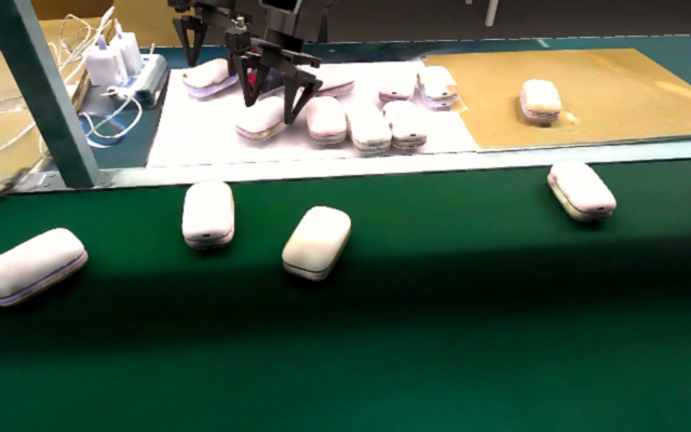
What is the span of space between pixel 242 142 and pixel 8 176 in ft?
1.025

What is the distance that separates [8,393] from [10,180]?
0.322 metres

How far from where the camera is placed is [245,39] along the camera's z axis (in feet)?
1.973

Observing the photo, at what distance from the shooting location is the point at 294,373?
17.21 inches

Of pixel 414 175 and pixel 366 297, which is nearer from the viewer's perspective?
pixel 366 297

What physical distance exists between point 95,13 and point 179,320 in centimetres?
143.0

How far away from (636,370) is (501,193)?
271mm

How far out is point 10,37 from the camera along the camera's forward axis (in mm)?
485

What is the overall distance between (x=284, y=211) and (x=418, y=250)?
17.8 centimetres

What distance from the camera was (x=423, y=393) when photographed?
1.396 ft

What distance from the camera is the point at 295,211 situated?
1.983 feet

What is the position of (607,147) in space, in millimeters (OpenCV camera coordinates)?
(405, -106, 724)

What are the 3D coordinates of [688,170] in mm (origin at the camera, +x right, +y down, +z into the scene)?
(509, -68, 693)

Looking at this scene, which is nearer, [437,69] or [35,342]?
[35,342]

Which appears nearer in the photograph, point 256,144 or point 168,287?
point 168,287

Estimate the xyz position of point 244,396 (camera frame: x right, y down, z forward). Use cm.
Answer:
(-9.1, 16.2, 41.9)

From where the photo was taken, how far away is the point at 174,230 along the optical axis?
22.55 inches

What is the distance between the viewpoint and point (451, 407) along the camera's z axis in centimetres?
41.6

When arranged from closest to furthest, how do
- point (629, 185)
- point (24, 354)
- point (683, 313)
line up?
point (24, 354) < point (683, 313) < point (629, 185)

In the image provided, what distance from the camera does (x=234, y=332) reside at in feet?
1.537

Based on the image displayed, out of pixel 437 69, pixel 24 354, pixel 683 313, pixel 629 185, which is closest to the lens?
pixel 24 354

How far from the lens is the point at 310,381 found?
431mm

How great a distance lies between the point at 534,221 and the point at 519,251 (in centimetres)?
6.2
